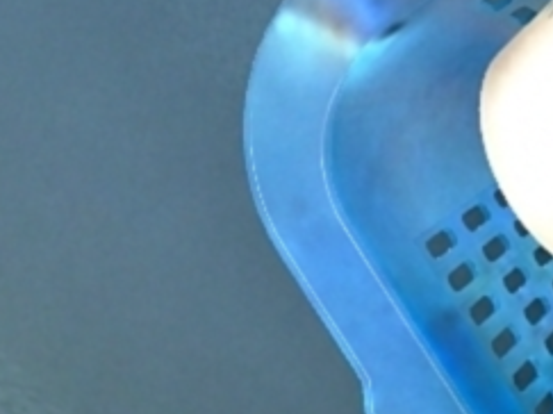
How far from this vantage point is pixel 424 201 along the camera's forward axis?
24.3 centimetres

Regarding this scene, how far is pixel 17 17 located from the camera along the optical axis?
1.188 ft

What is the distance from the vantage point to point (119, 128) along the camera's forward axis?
1.171 feet

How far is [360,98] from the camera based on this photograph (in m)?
0.23

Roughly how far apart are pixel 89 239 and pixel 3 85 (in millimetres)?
47

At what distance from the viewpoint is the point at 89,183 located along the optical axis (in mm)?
363

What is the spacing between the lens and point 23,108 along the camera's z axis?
0.37m

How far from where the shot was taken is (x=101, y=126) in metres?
0.36

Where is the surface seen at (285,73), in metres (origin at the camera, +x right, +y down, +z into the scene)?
(0.002, -0.022, 0.223)

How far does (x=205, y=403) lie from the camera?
36.1 centimetres

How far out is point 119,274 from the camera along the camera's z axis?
36.4 centimetres

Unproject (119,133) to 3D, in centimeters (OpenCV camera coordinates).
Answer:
(-4.1, -1.9, 35.7)

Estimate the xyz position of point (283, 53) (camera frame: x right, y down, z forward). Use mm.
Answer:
(1, -26, 222)
